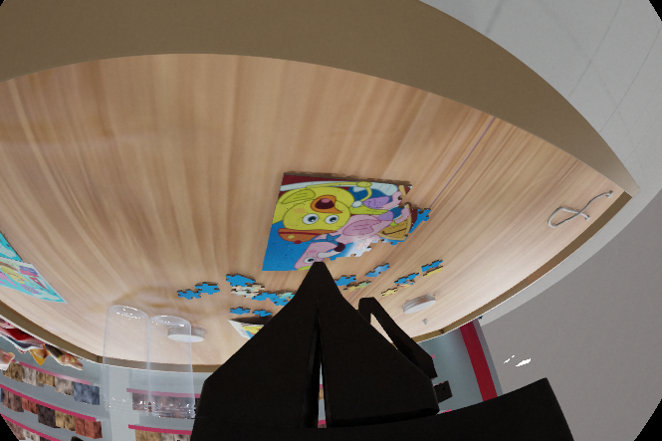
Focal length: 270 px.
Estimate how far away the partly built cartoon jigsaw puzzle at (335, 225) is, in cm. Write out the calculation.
Real span: about 7.3 cm
Endpoints: (294, 230), (402, 218)
Apparent span = sqrt((402 - 294)^2 + (230 - 218)^2) = 109 px
Depth = focal length * real span / apparent span = 270 * 7.3 / 109 = 18.1 cm
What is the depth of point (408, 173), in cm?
14.5
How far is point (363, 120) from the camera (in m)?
0.111
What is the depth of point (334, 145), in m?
0.119
